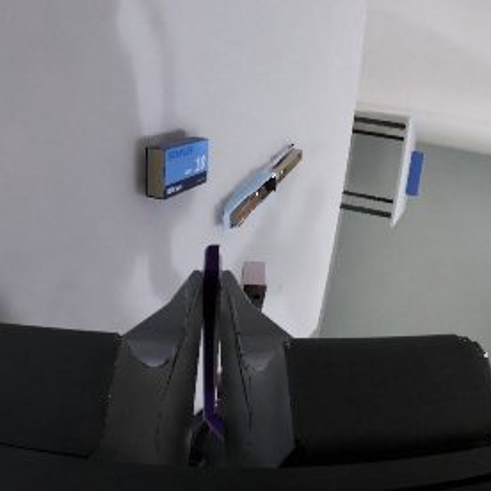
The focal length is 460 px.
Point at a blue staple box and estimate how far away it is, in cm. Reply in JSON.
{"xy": [191, 160], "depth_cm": 27.1}
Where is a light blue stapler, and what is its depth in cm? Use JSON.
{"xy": [237, 207], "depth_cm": 35.7}
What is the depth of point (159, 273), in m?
0.291
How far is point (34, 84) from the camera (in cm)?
17.0
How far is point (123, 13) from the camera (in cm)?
20.8
